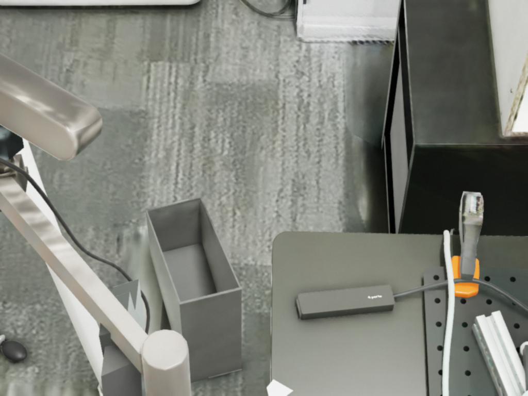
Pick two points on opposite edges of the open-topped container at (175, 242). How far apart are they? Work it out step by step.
True span ≈ 29.3 cm
Edges: (176, 201), (224, 374)
Span in pixels = √((224 - 176)² + (374 - 201)²) = 180 px
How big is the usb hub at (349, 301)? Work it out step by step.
True span ≈ 9.4 cm
Edges: (298, 307), (393, 297)
Span in pixels = √((393 - 298)² + (307 - 297)²) = 96 px
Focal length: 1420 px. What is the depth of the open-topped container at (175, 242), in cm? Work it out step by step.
Depth = focal length × true span / span in pixels = 1420 × 29.3 / 180 = 231.1 cm
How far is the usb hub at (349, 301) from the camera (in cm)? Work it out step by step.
Depth = focal length × true span / span in pixels = 1420 × 9.4 / 96 = 139.0 cm
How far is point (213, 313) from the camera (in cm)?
211.2
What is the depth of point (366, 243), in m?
1.436
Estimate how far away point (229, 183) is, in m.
2.507
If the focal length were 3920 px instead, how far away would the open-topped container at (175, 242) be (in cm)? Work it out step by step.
Depth = focal length × true span / span in pixels = 3920 × 29.3 / 180 = 638.1 cm
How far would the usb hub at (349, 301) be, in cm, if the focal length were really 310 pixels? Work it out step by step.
Depth = focal length × true span / span in pixels = 310 × 9.4 / 96 = 30.4 cm
